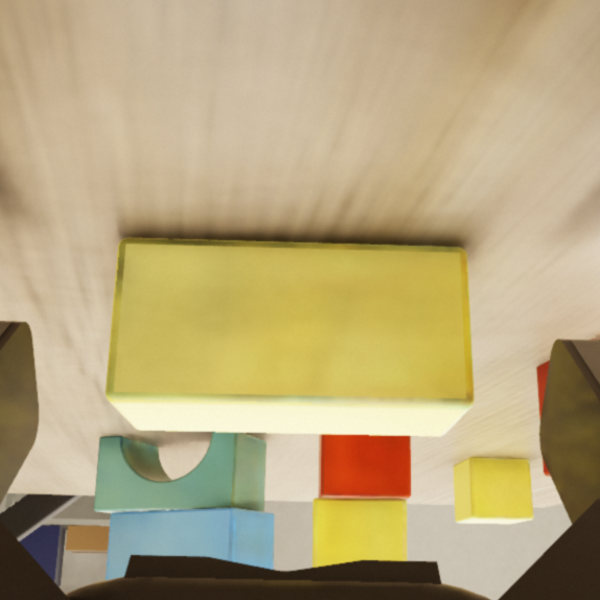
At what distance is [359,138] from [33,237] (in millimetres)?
67

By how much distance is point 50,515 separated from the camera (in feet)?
1.968

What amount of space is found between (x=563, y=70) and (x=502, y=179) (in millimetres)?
29

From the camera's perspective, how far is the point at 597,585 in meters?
0.076

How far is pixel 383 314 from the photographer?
0.496ft

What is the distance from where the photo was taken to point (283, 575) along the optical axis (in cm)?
8.7

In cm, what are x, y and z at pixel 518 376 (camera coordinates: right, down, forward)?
(6.3, 2.2, 25.2)

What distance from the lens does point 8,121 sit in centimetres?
12.0

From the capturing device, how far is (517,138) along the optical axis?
4.71 inches

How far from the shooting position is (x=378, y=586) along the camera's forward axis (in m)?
0.085

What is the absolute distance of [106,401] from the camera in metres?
0.297

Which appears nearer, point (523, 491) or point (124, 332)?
point (124, 332)

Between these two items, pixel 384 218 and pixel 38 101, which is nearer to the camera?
pixel 38 101

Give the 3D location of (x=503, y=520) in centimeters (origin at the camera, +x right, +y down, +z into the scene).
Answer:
(9.3, 10.0, 40.0)

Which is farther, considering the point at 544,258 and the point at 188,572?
the point at 544,258

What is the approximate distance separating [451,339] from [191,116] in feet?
0.197

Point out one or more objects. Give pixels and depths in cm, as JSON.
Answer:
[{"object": "yellow bar", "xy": [178, 317], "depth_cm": 15.0}, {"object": "green block", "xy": [239, 466], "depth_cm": 34.2}, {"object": "yellow cube", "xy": [478, 477], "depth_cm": 39.9}]

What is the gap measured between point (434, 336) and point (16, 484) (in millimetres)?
449
